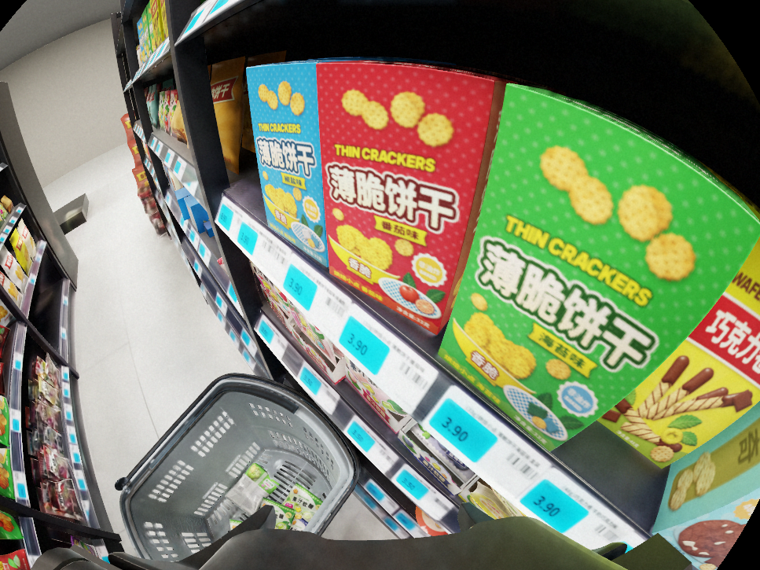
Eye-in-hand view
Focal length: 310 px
To grasp the surface at column 560, row 23, the jaws have to slide right.
For the fingertips to be even with the surface at column 560, row 23, the arm must advance 3cm.
The gripper, to aim squarely at the surface at column 474, row 249, must move in the image up.
With respect to the gripper tips, the lateral displacement of the surface at column 474, row 249 is 5cm to the right.
The forward distance from the fingertips along the approach axis to the surface at column 305, row 68 is 4cm.
The up/down move of the end effector in its own frame that lines it up with the surface at column 560, row 23 is 31cm up.
